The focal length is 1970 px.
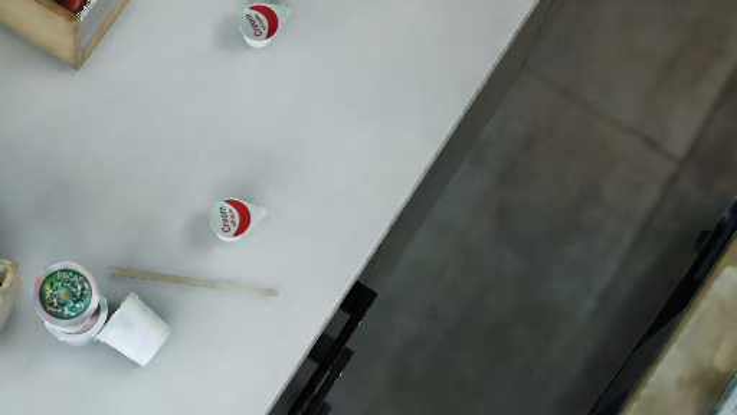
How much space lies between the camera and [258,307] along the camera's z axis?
160.0cm

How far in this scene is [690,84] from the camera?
2.660 meters

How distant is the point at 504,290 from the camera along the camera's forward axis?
99.97 inches

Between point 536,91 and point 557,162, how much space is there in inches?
4.03

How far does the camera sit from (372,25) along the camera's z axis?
1.690 m

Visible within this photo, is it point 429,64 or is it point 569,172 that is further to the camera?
point 569,172

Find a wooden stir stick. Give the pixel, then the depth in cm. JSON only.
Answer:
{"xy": [243, 290], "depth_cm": 160.1}

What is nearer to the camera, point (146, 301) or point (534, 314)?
point (146, 301)

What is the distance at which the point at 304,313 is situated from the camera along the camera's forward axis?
1603 millimetres

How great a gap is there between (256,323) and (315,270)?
67 millimetres

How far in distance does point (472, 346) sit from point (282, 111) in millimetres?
916

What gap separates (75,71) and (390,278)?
0.944 m

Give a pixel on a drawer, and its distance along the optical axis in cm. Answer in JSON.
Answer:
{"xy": [359, 291], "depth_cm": 173.1}

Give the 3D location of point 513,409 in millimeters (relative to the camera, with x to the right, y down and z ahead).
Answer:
(183, 256, 2491)

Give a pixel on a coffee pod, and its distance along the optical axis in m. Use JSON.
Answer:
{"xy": [134, 326], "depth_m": 1.540}

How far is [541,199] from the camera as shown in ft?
8.478

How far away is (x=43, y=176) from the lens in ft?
5.300

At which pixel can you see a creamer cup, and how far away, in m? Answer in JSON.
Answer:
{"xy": [254, 26], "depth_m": 1.647}

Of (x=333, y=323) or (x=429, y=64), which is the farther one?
(x=333, y=323)

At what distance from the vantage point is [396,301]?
2.519m

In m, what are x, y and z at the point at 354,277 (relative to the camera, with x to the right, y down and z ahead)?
(-0.011, 0.057, 1.620)
